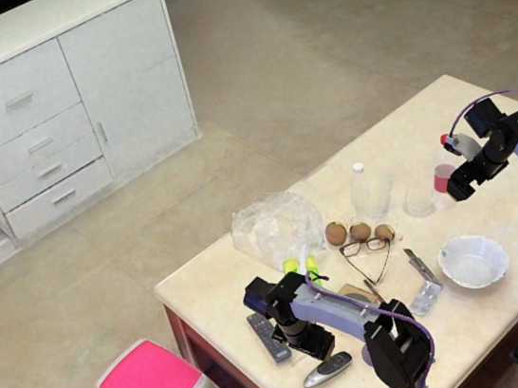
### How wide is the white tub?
The white tub: about 0.18 m.

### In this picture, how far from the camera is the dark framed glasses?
The dark framed glasses sit about 1.85 m away.

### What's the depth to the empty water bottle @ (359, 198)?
I'd estimate 1.85 m.

